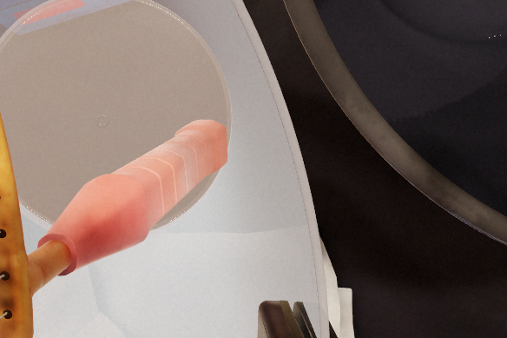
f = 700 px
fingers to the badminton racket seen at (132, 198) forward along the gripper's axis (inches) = 3
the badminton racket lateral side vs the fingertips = left
